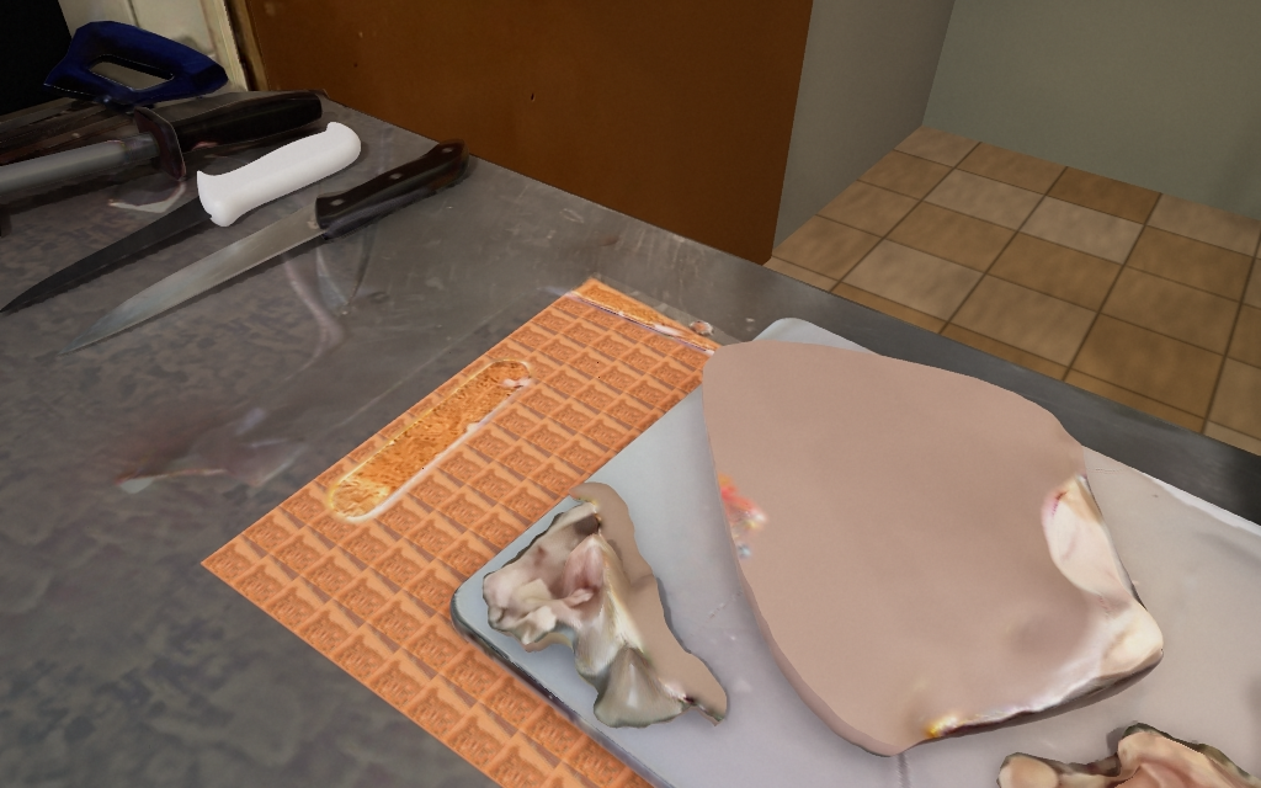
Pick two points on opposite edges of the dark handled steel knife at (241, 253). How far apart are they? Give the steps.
Actual size ~ 27.8 cm
Endpoints: (107, 312), (469, 155)
Size in pixels = sqrt((469 - 107)**2 + (312 - 155)**2) = 395 px
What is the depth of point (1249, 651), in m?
0.368
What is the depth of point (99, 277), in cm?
56.5
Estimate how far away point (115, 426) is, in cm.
45.9
